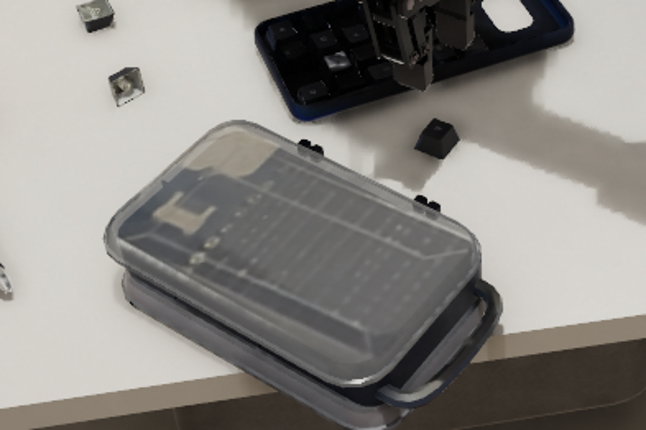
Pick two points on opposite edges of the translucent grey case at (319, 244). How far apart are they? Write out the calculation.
True span ≈ 10.5 cm
Edges: (245, 372), (360, 174)
Span in the image = √((360 - 245)² + (372 - 174)²) = 229 px
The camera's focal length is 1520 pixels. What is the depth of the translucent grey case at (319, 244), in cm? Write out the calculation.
Depth = focal length × true span / span in the image = 1520 × 10.5 / 229 = 69.7 cm
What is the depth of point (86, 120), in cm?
82.3
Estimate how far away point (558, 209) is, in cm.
76.8
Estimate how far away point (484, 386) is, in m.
1.425
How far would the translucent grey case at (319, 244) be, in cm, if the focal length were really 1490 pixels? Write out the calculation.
Depth = focal length × true span / span in the image = 1490 × 10.5 / 229 = 68.3 cm
